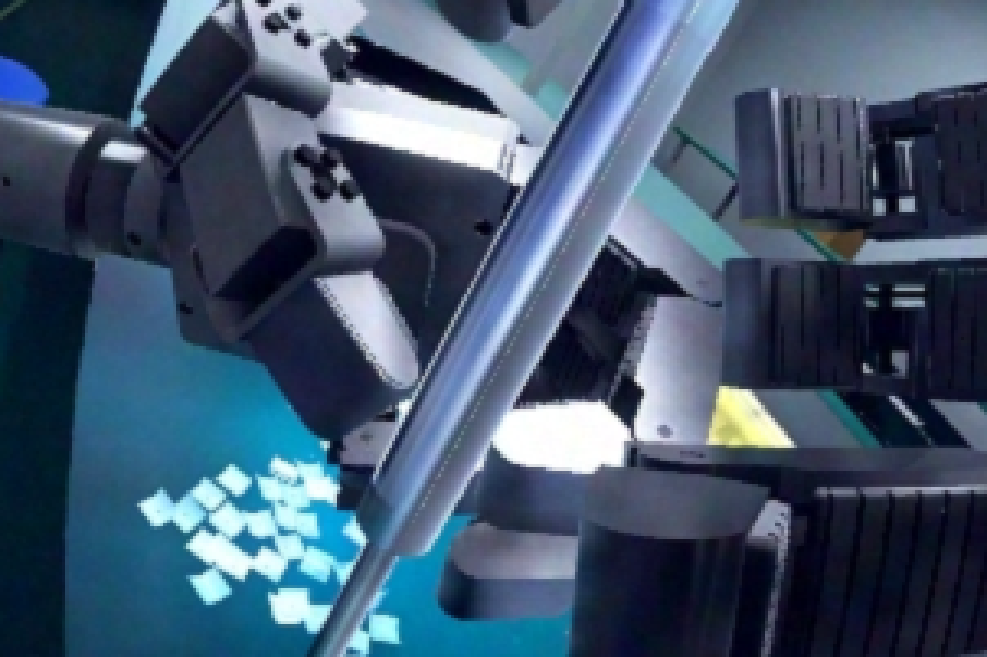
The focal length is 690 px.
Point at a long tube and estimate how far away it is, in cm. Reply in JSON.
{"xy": [602, 174], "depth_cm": 10.1}
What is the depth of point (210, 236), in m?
0.118
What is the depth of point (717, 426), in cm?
55.0
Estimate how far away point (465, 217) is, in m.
0.185
